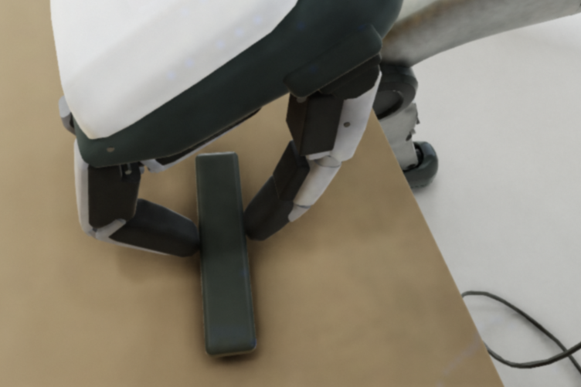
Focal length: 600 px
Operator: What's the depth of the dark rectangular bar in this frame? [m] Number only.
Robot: 0.239
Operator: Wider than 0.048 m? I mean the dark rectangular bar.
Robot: no
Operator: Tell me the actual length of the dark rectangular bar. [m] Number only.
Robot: 0.089
